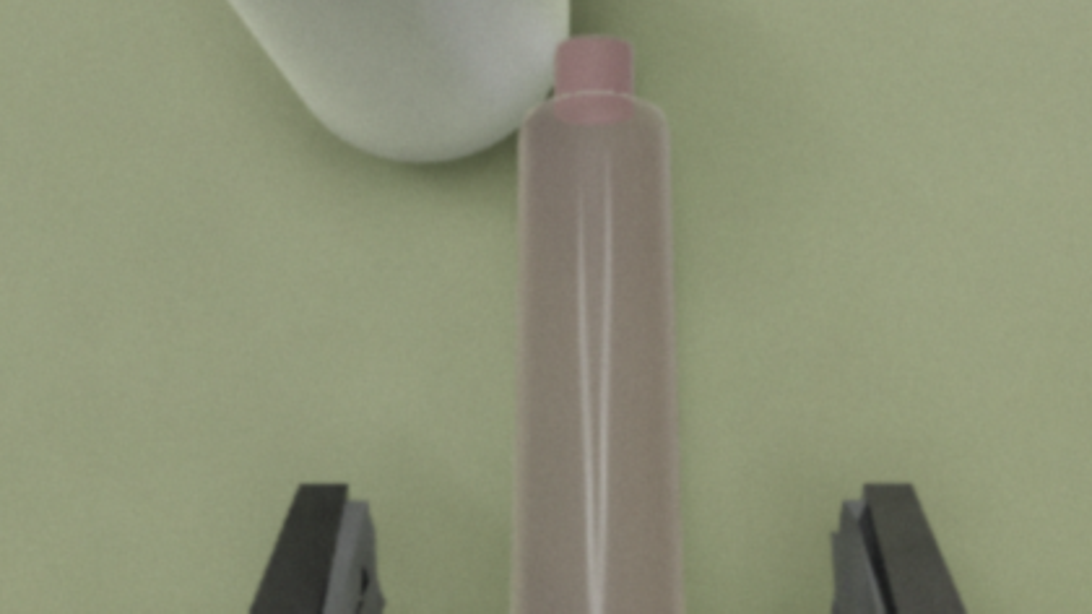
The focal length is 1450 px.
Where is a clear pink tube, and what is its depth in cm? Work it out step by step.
Pixel: (586, 388)
Opposite edges: (515, 323), (676, 323)
Size in pixels = 676 - 515 = 161 px
True size ≈ 2.0 cm
Distance = focal length * true size / size in pixels = 1450 * 2.0 / 161 = 18.0 cm
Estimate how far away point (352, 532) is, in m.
0.126
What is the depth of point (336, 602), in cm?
11.8
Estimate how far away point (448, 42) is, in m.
0.155
